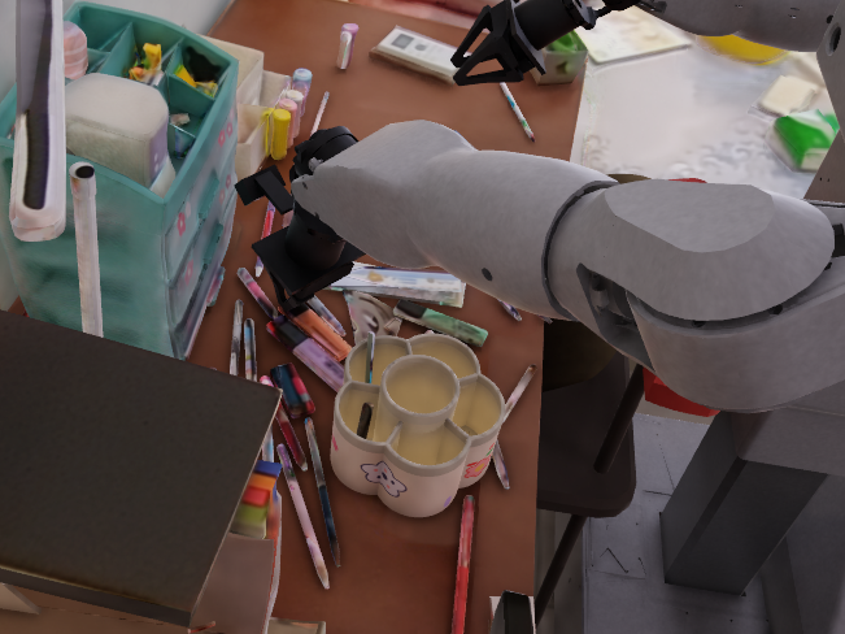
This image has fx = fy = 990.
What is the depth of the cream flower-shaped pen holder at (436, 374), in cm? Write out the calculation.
Actual span ≈ 17.4 cm
Edge pixels: (392, 510), (439, 333)
Span in pixels = √((439 - 392)² + (510 - 333)²) = 183 px
Depth = focal length × actual span / span in pixels = 990 × 17.4 / 183 = 94.1 cm
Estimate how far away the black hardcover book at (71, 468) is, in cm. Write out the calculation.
Actual span ≈ 15.0 cm
Edge pixels: (38, 590), (107, 339)
Span in pixels = √((107 - 38)² + (590 - 339)²) = 260 px
Depth = focal length × actual span / span in pixels = 990 × 15.0 / 260 = 57.1 cm
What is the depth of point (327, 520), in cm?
89.2
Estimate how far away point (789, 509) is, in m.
1.31
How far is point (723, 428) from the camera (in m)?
1.33
